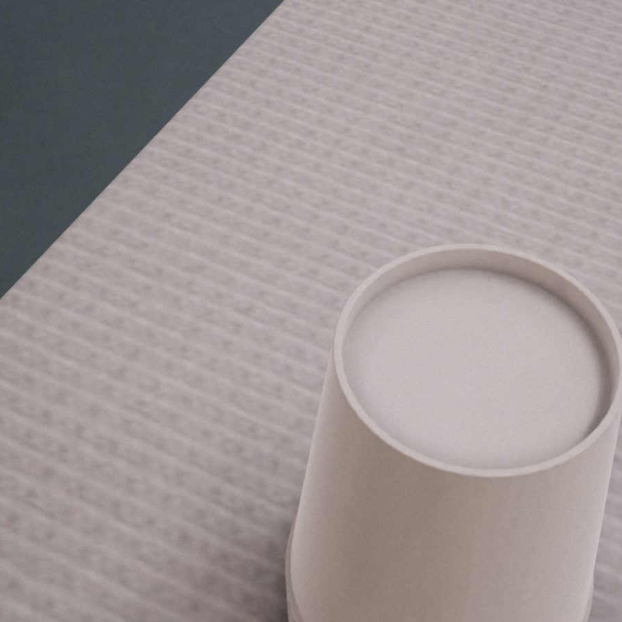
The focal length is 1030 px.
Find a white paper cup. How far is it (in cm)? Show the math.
Position in the image: (477, 392)
Endpoints: (312, 440), (608, 486)
Span in pixels = √((608 − 312)² + (486 − 440)²) = 300 px
True span ≈ 5.5 cm
Depth = focal length × true span ÷ span in pixels = 1030 × 5.5 ÷ 300 = 18.9 cm
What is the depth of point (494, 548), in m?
0.18
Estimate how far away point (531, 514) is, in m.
0.17
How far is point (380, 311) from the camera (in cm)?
19.3
